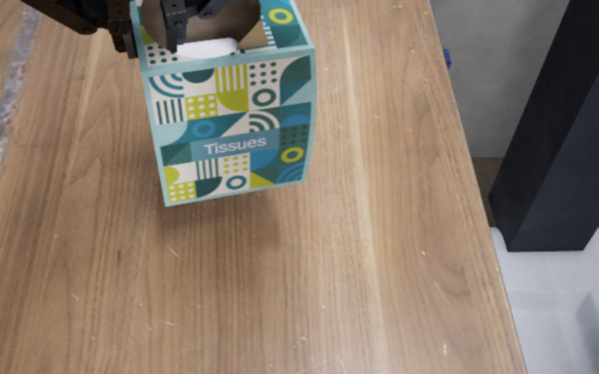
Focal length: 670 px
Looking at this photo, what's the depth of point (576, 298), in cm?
116.6 cm
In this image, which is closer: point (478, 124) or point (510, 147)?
Point (510, 147)
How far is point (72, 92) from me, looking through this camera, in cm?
70.6 cm
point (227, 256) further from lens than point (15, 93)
No
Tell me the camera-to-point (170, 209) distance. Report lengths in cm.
61.4 cm
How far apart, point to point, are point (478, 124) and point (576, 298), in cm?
69.3 cm
